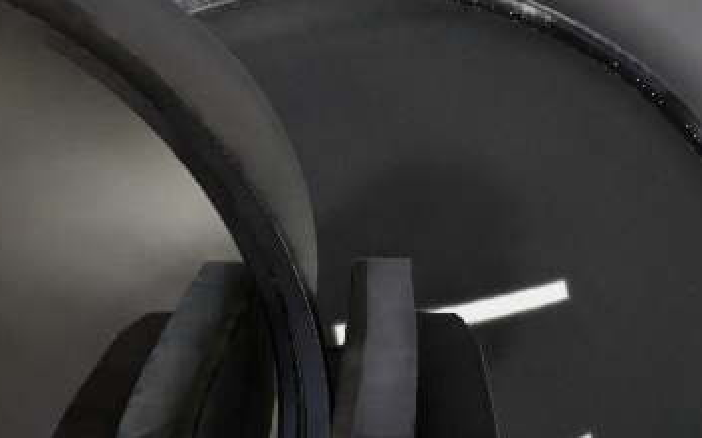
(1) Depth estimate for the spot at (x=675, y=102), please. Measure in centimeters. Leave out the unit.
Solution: 25.1
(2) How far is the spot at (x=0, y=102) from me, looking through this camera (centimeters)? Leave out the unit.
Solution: 13.2
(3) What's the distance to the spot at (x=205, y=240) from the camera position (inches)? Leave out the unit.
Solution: 5.4
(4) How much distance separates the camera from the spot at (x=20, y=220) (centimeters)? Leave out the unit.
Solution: 13.8
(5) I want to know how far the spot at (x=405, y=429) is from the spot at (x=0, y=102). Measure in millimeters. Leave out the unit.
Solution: 78
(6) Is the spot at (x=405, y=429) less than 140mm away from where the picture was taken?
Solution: yes
